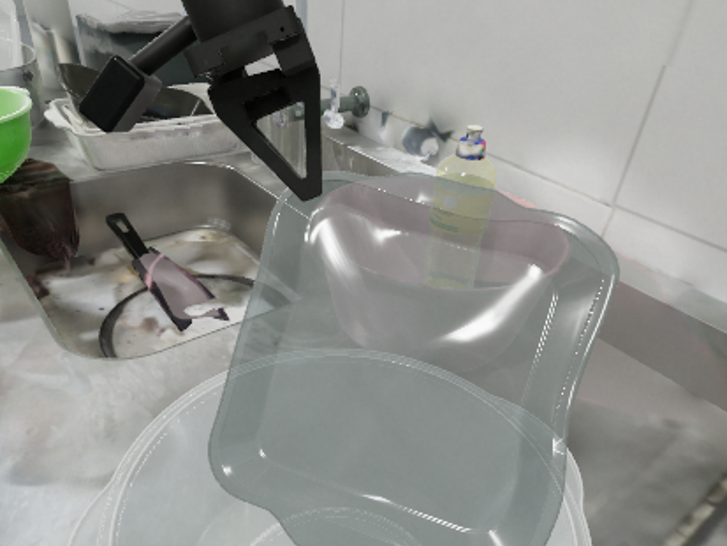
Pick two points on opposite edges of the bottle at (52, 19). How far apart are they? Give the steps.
Actual span ≈ 9.6 cm
Opposite edges: (28, 25), (70, 15)
Apparent span = √((70 − 28)² + (25 − 15)²) = 43 px
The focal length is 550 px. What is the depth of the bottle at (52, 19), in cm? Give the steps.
Distance from the camera = focal length × actual span / apparent span = 550 × 9.6 / 43 = 122.8 cm
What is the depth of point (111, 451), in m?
0.501
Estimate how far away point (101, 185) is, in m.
0.996
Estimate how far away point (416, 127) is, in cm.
88.9
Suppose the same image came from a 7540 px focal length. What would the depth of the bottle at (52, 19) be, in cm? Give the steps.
Distance from the camera = focal length × actual span / apparent span = 7540 × 9.6 / 43 = 1683.3 cm
